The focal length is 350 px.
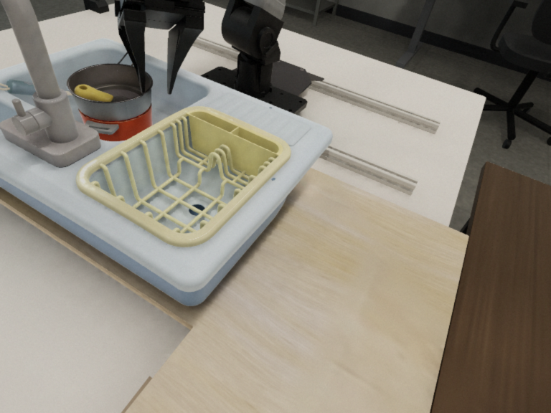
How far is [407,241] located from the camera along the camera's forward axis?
1.481 feet

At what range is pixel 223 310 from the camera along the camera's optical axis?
13.91 inches

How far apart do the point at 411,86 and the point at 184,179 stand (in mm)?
615

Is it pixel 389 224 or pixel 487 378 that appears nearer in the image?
pixel 487 378

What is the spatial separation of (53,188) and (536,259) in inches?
23.74

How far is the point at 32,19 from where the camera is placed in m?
0.27

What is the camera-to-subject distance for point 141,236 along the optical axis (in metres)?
0.29

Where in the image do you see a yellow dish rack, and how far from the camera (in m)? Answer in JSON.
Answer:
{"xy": [247, 148], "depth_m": 0.405}

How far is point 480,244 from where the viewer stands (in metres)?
0.51

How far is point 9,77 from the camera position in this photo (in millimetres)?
446

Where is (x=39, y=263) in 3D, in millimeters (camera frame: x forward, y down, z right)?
(377, 61, -252)

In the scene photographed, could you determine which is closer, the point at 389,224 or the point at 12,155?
the point at 12,155

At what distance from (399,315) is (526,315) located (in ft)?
0.61

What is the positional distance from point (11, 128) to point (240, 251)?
10.07 inches

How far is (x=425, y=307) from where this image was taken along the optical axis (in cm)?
38.5

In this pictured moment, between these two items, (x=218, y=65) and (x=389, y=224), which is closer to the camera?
(x=389, y=224)

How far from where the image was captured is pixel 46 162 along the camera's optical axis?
341 millimetres

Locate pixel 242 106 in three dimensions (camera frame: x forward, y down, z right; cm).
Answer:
(45.7, -12.9, -4.3)
